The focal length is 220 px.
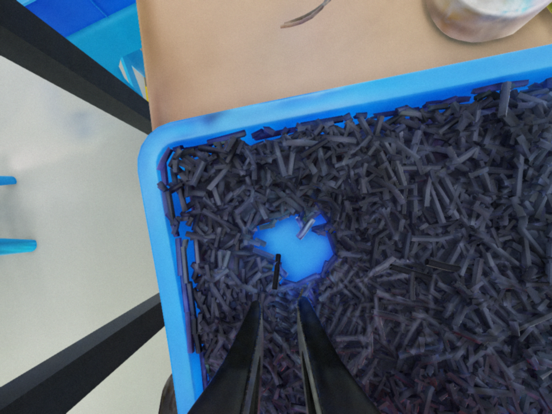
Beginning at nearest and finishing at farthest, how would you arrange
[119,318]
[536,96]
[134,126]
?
[536,96]
[119,318]
[134,126]

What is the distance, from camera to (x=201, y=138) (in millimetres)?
103

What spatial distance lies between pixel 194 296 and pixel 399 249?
0.338 ft

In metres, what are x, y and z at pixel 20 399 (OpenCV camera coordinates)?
(-0.256, 0.193, 0.219)

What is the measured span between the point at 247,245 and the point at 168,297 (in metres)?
0.044

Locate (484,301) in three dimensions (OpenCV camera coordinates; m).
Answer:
(0.089, 0.040, 0.093)

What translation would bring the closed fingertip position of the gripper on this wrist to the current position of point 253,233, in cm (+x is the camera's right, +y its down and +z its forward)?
(-1.4, -3.1, 1.9)

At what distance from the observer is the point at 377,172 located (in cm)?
9.9

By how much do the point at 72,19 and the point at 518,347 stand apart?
2.397 feet

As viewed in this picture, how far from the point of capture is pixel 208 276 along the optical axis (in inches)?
4.21

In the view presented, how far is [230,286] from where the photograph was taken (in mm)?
110

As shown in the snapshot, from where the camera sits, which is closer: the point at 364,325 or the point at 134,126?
the point at 364,325

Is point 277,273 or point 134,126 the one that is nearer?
point 277,273

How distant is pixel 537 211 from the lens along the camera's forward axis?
9.0 cm

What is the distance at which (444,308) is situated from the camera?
0.099 meters

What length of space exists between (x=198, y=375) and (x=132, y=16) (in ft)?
2.099

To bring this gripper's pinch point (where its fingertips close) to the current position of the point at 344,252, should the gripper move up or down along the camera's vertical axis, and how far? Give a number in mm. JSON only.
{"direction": "up", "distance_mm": 22}

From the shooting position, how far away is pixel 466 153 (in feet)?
0.310

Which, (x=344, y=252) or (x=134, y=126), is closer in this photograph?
(x=344, y=252)

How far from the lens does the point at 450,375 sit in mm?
91

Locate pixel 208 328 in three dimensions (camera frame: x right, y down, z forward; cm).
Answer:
(-3.2, 5.6, 10.2)

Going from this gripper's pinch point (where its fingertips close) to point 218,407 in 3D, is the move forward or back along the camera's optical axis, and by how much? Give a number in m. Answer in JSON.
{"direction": "back", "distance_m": 0.048}

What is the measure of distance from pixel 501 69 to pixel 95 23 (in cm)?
66.2

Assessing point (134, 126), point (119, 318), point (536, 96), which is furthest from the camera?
point (134, 126)

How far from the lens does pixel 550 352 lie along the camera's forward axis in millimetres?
91

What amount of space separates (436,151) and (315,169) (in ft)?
0.184

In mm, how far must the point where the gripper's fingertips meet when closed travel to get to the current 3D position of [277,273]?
19
